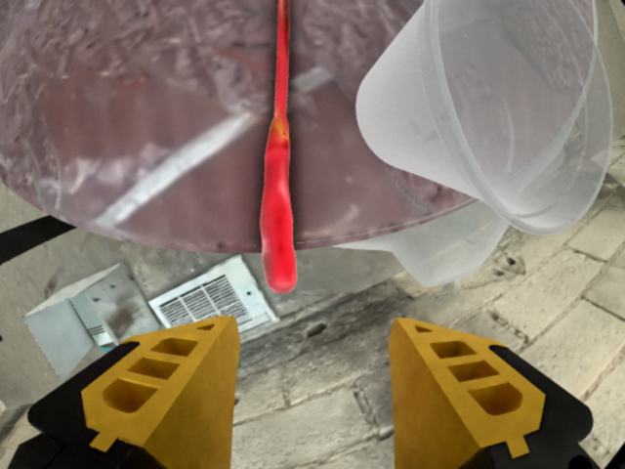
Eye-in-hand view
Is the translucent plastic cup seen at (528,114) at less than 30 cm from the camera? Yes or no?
yes
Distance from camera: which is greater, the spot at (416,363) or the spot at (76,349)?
the spot at (76,349)
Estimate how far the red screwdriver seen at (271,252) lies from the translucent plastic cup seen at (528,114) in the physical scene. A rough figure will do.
19 cm
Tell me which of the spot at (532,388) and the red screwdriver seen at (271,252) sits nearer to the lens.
the spot at (532,388)
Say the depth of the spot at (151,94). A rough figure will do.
16 cm
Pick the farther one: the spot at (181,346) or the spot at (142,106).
the spot at (142,106)
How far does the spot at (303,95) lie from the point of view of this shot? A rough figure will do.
18 cm
